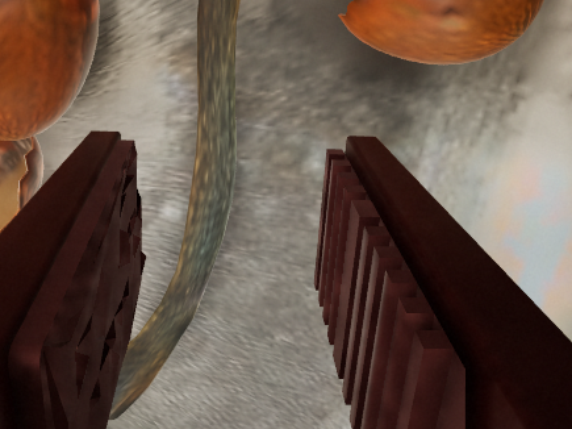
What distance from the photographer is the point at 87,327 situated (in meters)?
0.05

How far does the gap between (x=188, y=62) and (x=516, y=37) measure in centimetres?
7.9

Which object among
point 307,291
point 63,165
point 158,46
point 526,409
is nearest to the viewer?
point 526,409

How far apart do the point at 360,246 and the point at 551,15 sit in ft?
0.38

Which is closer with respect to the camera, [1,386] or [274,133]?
[1,386]

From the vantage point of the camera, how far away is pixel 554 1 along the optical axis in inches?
5.75

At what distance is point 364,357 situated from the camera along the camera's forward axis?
0.05 meters

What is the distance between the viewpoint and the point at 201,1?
14.5cm

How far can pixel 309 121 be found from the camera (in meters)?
0.17

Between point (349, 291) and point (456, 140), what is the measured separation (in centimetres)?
12.3

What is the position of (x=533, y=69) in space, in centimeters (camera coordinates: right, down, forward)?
(6.2, -3.6, 15.2)

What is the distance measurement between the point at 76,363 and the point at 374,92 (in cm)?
13.8

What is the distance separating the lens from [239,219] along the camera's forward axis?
0.18m

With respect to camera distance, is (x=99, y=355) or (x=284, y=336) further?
(x=284, y=336)

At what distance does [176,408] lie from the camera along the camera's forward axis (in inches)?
7.94

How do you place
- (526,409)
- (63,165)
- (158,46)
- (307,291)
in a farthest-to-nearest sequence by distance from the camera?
(307,291), (158,46), (63,165), (526,409)

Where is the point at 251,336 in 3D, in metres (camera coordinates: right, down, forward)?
(-0.012, 0.041, 0.195)

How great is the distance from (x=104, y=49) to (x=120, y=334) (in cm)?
10.5

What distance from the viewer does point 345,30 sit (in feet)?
0.52

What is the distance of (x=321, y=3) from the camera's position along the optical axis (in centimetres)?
15.4

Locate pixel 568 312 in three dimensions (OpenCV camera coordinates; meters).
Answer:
(0.067, 0.024, 0.146)

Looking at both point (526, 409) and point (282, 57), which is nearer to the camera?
point (526, 409)
